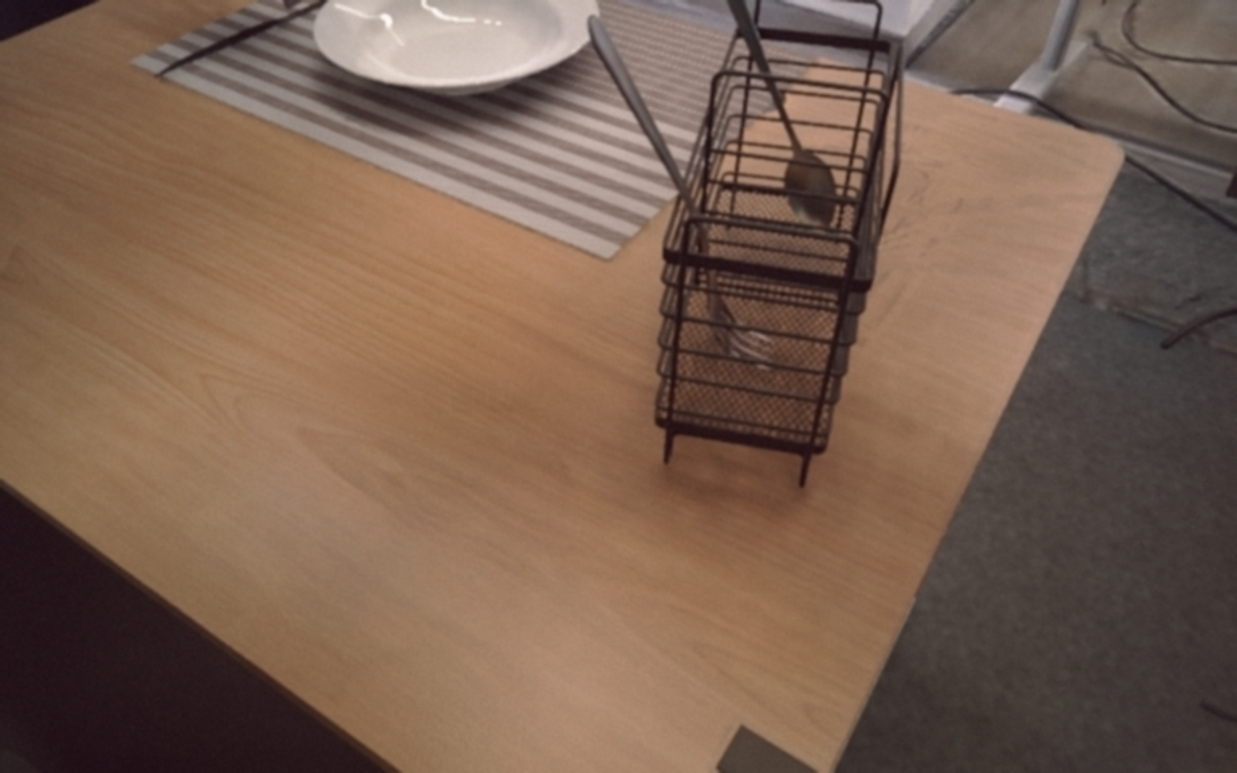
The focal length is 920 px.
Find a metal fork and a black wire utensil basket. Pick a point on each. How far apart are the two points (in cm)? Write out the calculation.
Metal fork: pixel (656, 139), depth: about 34.8 cm
Black wire utensil basket: pixel (851, 290), depth: about 33.9 cm
Difference in the image plane: about 9.3 cm
Depth difference = 34.8 - 33.9 = 0.9 cm
Straight-line distance = sqrt(difference in the image plane^2 + depth difference^2) = sqrt(9.3^2 + 0.9^2) = 9.3 cm
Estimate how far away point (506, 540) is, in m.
0.408
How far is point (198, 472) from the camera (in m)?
0.434
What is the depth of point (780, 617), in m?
0.382
